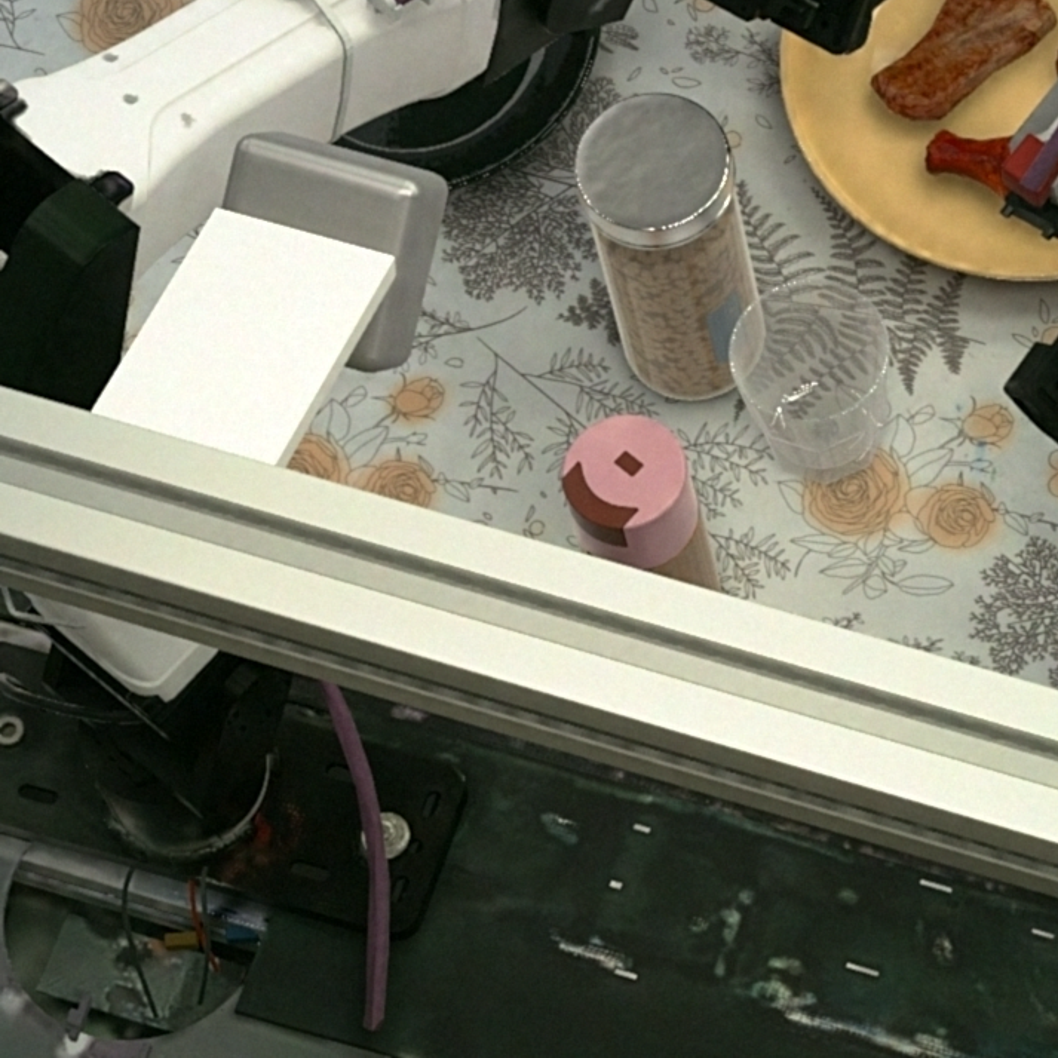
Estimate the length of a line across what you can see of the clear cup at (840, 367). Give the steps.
True size ≈ 5.8 cm
Opposite edges: (748, 410), (890, 344)
Apparent size = √((890 - 748)² + (410 - 344)²) = 157 px
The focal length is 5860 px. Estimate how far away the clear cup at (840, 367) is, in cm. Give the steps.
Distance from the camera = focal length × true size / apparent size = 5860 × 5.8 / 157 = 216.5 cm
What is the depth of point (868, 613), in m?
2.210
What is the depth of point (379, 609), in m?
1.115
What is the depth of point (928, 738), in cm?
110.2
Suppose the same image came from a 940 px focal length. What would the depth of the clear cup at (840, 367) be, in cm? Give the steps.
Distance from the camera = focal length × true size / apparent size = 940 × 5.8 / 157 = 34.7 cm
